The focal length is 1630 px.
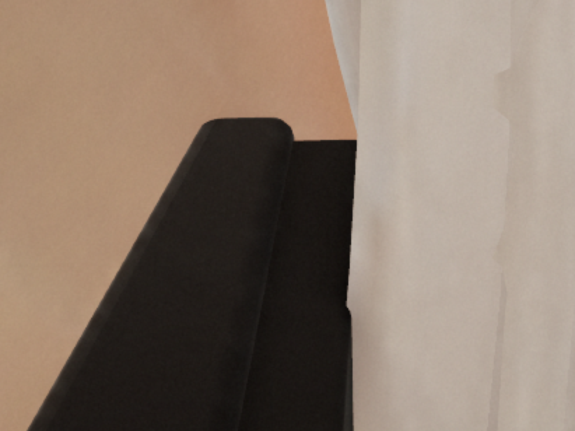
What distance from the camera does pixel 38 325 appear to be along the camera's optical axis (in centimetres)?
33.5

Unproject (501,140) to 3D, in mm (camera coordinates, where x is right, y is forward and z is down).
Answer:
(7, 54, -2)

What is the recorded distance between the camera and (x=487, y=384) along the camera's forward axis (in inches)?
2.09

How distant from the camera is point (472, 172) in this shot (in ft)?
0.177

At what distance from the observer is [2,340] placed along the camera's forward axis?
326mm

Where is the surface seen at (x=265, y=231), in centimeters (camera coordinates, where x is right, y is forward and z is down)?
(-0.1, 6.0, 0.1)

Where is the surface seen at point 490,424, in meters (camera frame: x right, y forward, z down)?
(0.007, 0.053, 0.007)

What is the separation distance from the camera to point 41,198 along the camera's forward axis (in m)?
0.320

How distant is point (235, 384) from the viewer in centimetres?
4.9

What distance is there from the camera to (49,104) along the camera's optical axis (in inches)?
12.26

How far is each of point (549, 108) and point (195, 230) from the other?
1.4 centimetres

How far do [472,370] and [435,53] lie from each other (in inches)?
0.42

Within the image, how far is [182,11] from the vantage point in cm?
33.8

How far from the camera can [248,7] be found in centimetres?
36.0
